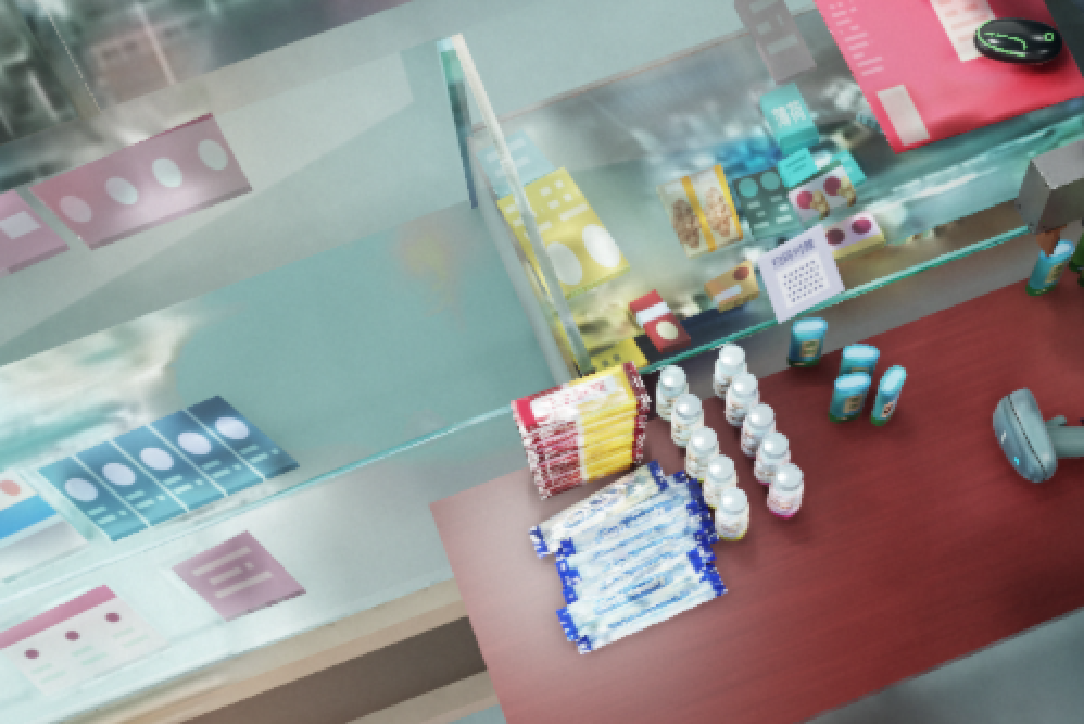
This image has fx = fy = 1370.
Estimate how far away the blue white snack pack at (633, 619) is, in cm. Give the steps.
Actual size ≈ 18.1 cm
Edge pixels: (578, 648), (720, 576)
Size in pixels = √((720 − 578)² + (648 − 576)²) = 159 px
Depth = focal length × actual size ÷ size in pixels = 1370 × 18.1 ÷ 159 = 156.0 cm
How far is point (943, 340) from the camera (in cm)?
165.1
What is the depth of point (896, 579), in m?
1.531
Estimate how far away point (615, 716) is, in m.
1.501
